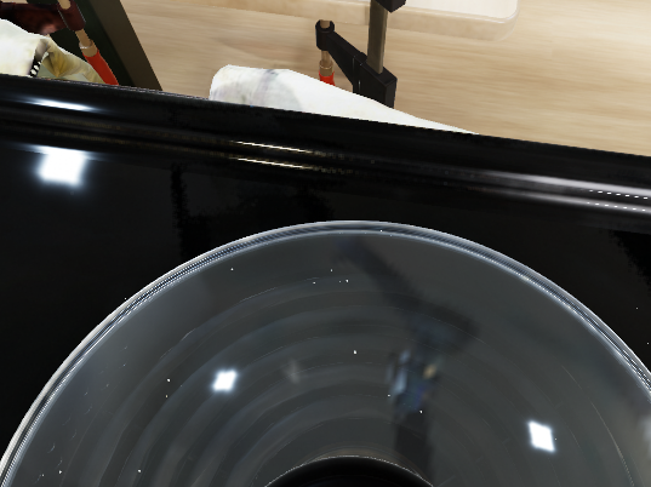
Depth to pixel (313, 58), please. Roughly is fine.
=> 145 centimetres
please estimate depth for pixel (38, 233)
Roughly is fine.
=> 24 centimetres
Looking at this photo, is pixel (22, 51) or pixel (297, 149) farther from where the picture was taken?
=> pixel (22, 51)
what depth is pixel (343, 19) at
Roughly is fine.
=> 49 centimetres
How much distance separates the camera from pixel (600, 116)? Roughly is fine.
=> 134 centimetres
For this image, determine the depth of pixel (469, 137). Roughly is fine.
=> 24 centimetres
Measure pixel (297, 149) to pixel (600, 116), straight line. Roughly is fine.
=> 133 centimetres
